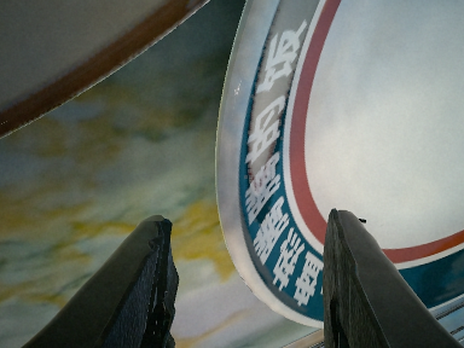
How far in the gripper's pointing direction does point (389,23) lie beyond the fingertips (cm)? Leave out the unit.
3.4

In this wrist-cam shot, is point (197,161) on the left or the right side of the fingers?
left

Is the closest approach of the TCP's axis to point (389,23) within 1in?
no

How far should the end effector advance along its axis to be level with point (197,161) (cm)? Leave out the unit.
2.2

